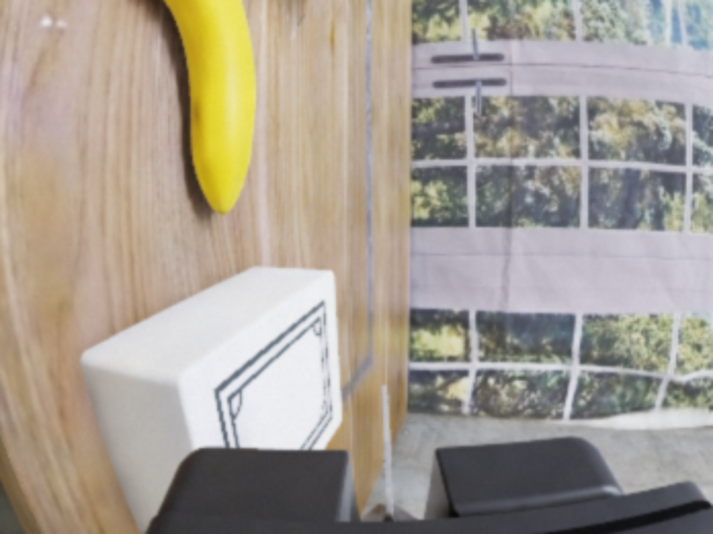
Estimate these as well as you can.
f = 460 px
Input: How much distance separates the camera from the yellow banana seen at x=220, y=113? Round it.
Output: about 22 cm
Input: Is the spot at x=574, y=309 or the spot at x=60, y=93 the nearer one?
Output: the spot at x=60, y=93
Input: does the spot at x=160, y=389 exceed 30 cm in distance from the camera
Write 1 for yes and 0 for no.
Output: 0
